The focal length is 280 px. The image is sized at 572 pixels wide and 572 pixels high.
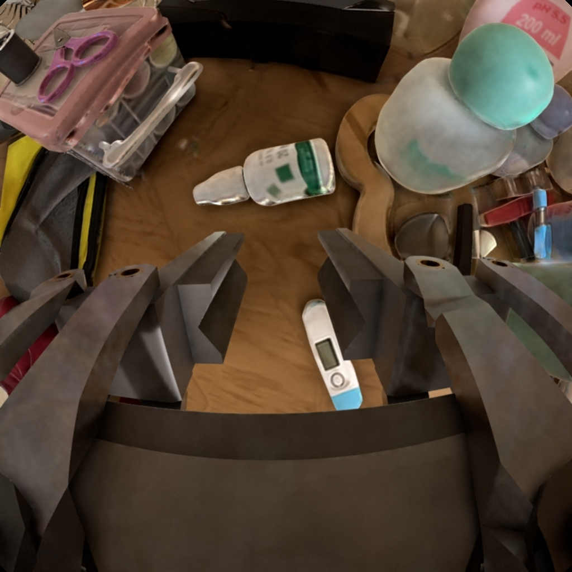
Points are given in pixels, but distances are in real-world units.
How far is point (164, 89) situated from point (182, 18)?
0.192 ft

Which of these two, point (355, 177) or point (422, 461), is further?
point (355, 177)

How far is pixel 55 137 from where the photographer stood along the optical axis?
8.2 centimetres

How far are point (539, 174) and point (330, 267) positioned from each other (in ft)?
0.57

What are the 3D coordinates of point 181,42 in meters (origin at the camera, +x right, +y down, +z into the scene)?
(-0.074, -0.172, 0.131)

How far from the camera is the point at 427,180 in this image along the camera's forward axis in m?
0.11

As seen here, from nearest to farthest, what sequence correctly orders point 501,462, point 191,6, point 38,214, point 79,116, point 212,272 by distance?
point 501,462
point 212,272
point 79,116
point 191,6
point 38,214

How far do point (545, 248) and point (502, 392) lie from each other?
19.6 centimetres

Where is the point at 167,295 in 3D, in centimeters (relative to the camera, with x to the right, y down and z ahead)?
(-2.3, 0.2, 5.1)

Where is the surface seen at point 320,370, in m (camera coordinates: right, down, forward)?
(0.021, 0.050, 0.157)

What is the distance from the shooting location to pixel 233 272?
101 mm

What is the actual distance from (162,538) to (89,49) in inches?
7.23

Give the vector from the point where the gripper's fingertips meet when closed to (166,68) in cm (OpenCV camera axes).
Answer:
(-6.7, -11.3, 0.2)

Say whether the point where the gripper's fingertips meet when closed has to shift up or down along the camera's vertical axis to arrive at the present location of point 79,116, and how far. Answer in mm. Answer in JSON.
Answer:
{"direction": "up", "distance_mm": 68}

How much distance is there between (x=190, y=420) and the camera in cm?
2.2

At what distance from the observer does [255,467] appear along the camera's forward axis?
0.057 feet

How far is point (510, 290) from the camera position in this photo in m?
0.04

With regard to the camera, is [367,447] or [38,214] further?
[38,214]

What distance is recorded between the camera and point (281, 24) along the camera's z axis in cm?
10.8

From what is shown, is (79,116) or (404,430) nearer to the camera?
(404,430)

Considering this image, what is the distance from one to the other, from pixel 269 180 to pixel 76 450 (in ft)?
0.43

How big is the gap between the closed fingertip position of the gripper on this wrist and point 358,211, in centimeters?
5.9

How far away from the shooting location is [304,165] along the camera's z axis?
125mm

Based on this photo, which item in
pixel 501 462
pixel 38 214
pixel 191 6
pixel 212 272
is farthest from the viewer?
pixel 38 214

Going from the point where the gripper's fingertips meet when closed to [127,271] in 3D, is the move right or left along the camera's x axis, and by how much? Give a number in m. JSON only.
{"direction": "left", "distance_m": 0.030}

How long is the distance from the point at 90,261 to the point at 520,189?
29.5 cm

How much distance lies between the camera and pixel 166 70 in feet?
0.38
